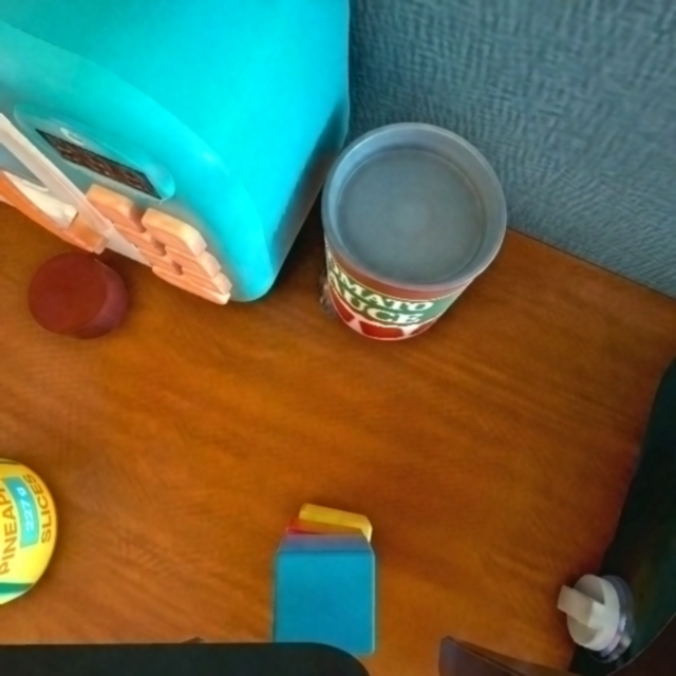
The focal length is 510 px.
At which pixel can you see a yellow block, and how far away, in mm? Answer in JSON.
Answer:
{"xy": [320, 514], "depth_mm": 213}

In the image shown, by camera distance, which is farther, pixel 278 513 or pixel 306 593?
pixel 278 513

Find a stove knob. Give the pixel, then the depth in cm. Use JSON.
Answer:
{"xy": [597, 616], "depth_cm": 20.6}

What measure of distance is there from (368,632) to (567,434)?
0.495ft

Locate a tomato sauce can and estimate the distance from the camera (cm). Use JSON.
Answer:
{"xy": [387, 222], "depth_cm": 19.5}

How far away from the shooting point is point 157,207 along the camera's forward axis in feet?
0.507

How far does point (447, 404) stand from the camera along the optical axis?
25.2 centimetres

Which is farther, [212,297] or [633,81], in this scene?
[212,297]

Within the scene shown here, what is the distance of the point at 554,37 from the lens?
165 mm

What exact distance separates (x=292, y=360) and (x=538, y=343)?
12.7 cm

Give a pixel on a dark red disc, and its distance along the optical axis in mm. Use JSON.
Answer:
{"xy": [75, 294], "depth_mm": 241}

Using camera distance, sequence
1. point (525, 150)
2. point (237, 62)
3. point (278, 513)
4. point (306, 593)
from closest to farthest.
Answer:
point (237, 62), point (306, 593), point (525, 150), point (278, 513)

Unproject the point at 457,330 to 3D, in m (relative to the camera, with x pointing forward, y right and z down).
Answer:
(0.260, 0.062, -0.004)

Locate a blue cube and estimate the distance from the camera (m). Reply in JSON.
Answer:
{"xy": [317, 590], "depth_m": 0.153}

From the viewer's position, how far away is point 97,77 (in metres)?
0.114

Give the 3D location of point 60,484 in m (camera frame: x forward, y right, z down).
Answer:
(0.239, -0.131, 0.069)

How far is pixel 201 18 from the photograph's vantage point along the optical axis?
0.123 m

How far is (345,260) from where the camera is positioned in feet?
0.594

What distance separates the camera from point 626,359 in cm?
26.0

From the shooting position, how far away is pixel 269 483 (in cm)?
24.2

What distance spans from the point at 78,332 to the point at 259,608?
0.154 m

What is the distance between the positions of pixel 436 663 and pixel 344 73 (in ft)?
0.836
